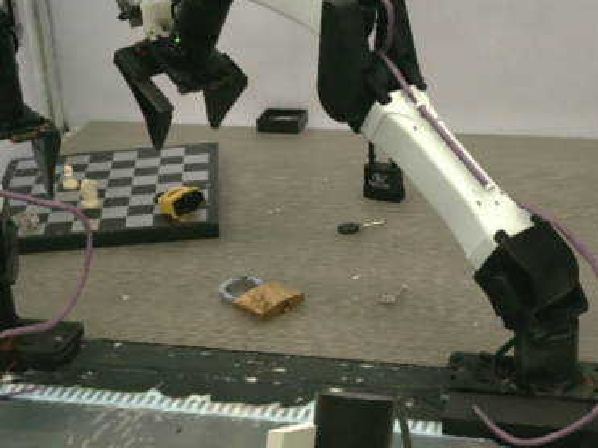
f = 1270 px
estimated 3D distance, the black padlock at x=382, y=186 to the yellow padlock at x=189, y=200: 0.26 metres
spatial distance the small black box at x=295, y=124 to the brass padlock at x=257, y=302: 0.60 metres
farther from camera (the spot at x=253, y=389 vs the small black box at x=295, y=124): the small black box at x=295, y=124
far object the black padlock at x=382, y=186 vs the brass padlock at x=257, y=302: the black padlock
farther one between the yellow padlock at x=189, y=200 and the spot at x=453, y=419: the yellow padlock at x=189, y=200
